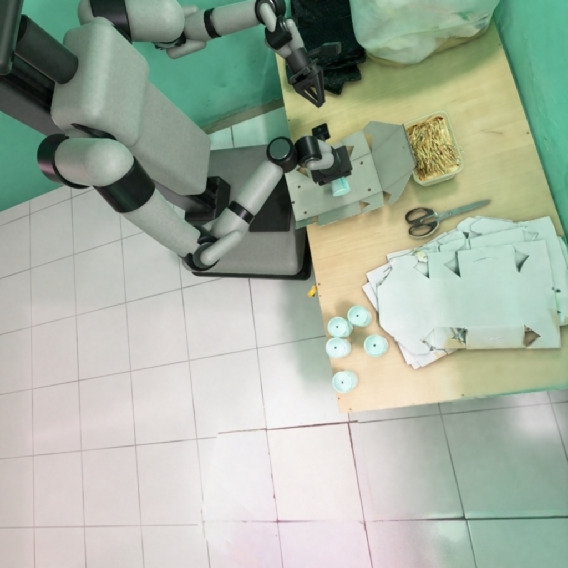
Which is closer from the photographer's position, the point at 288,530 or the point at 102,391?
the point at 288,530

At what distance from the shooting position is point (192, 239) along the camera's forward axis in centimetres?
78.8

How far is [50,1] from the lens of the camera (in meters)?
1.070

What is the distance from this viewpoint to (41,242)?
1.991 meters

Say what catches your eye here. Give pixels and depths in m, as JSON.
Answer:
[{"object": "clear plastic tub", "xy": [437, 178], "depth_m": 0.952}, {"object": "flat cardboard sheets", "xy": [487, 294], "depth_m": 0.916}, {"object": "pale grey cardboard box", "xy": [329, 211], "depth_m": 1.113}]

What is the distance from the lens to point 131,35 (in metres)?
0.762

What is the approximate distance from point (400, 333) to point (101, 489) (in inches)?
57.92

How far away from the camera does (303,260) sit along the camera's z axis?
1.330 m

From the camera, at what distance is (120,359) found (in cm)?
169.5

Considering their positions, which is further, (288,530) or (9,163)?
(9,163)

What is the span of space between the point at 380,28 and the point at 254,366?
3.760ft

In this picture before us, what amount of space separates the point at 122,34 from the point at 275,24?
1.202 ft

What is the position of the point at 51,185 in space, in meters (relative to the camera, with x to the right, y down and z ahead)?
(-1.207, -0.511, 1.970)

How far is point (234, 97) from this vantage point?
5.088 feet

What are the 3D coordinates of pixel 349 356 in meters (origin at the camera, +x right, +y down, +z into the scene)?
(0.179, 0.199, 1.034)

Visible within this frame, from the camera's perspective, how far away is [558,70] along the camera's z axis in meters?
0.754

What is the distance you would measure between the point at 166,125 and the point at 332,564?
4.643ft
